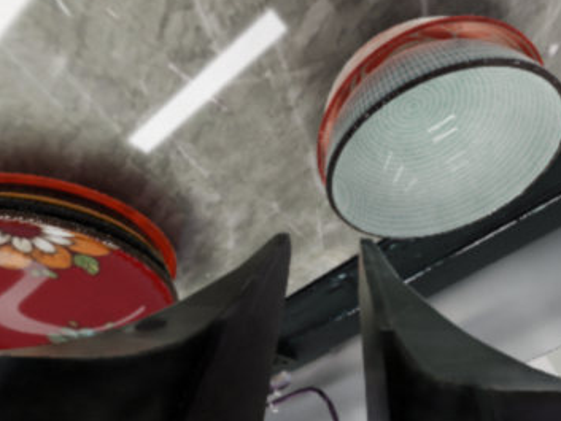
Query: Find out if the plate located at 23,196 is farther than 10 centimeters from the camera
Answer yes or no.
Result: Yes.
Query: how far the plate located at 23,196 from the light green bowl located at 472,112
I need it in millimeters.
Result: 232 millimeters.
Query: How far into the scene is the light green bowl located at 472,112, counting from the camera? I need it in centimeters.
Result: 17.5 centimeters.
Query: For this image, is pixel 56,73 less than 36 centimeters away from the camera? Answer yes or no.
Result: Yes.
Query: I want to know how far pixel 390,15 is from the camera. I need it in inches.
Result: 6.9 inches.
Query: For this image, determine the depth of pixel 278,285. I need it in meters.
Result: 0.127 meters.
